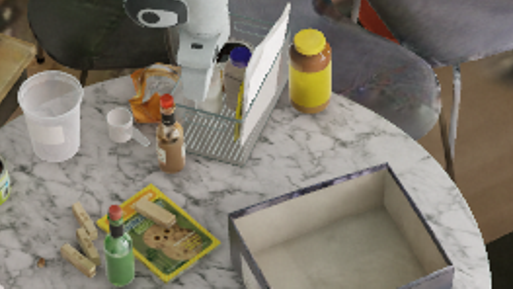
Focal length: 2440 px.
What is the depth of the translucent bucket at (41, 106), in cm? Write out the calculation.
True span ≈ 16.4 cm
Edge pixels: (43, 72), (69, 158)
Span in pixels = sqrt((69 - 43)^2 + (158 - 72)^2) = 90 px
Depth = focal length * true span / span in pixels = 2440 * 16.4 / 90 = 444.6 cm
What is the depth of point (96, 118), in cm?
452.1
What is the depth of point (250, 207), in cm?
420.5
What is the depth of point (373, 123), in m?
4.50
